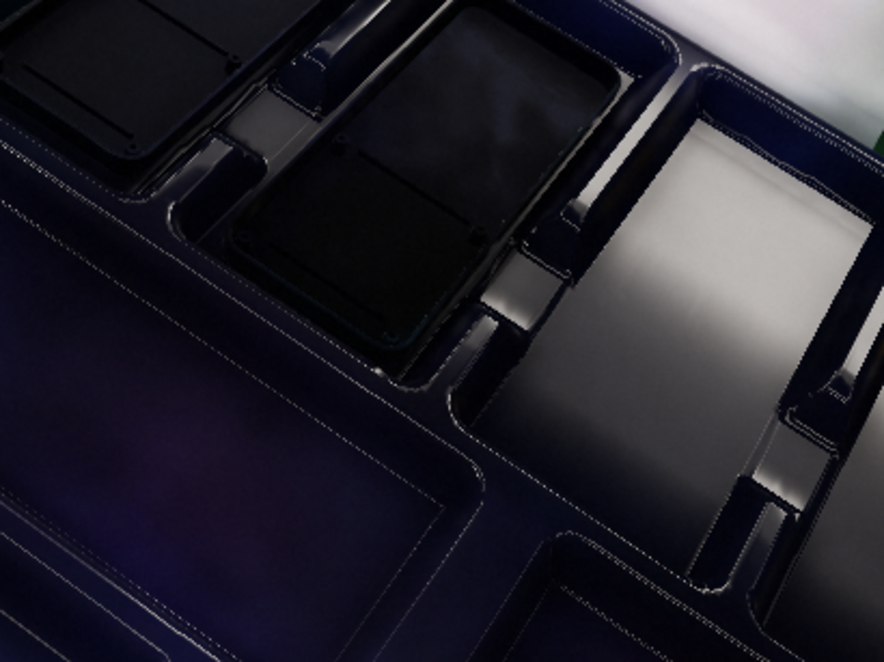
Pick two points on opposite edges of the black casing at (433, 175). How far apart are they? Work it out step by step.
True span ≈ 5.4 cm
Opposite edges: (347, 105), (504, 232)
Span in pixels = √((504 − 347)² + (232 − 105)²) = 202 px
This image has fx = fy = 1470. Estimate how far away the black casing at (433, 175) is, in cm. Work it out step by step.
Distance from the camera = focal length × true span / span in pixels = 1470 × 5.4 / 202 = 39.3 cm
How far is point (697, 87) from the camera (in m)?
0.414
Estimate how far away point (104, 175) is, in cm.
35.6
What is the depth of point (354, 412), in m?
0.326
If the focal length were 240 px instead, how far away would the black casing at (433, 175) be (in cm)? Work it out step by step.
Distance from the camera = focal length × true span / span in pixels = 240 × 5.4 / 202 = 6.4 cm
